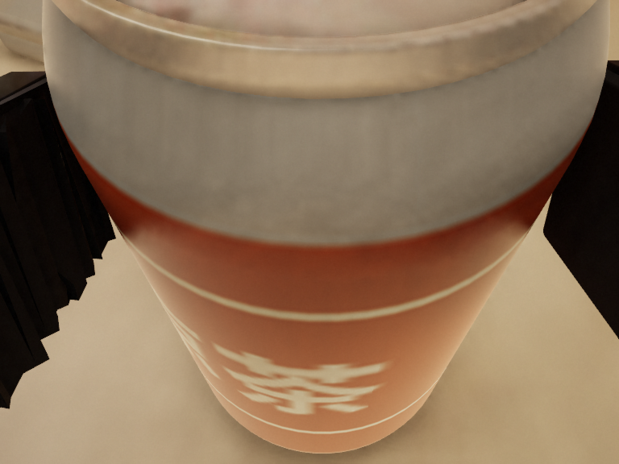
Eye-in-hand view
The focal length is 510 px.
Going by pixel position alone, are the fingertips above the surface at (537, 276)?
Yes.
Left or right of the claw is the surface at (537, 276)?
Right.
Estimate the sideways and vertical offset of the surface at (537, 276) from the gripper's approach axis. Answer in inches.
2.7 in to the right and 2.4 in down.
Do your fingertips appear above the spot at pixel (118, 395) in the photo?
Yes.
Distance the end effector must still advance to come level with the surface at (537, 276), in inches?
2.2 in.
